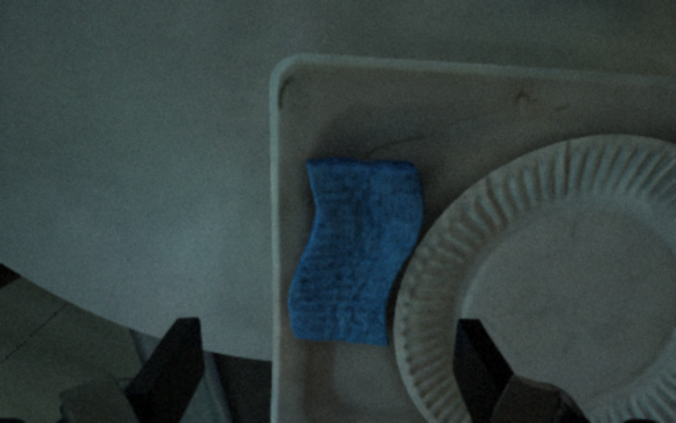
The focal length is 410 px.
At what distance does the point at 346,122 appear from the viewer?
21.9cm

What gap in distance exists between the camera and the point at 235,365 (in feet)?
4.357

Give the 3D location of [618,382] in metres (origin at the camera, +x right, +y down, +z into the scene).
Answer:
(0.189, 0.115, 0.274)

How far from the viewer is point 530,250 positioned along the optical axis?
245 mm

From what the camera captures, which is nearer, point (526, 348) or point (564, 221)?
point (564, 221)

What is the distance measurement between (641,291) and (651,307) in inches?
0.57

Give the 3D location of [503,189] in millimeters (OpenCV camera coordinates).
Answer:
(91, -12, 223)

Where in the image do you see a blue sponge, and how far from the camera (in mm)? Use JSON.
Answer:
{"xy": [325, 280], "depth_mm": 232}

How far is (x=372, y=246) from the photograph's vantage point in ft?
0.738

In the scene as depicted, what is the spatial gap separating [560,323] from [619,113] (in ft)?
0.430

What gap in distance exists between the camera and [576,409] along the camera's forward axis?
0.321 feet

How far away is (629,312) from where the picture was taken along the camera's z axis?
25.9cm

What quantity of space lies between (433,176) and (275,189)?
9.0 cm

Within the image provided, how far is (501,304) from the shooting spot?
0.255m

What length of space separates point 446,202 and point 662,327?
0.168 m

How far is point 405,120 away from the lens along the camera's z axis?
22.0cm

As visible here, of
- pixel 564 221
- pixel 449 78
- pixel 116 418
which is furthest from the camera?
pixel 564 221

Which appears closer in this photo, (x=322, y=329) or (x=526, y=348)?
(x=322, y=329)
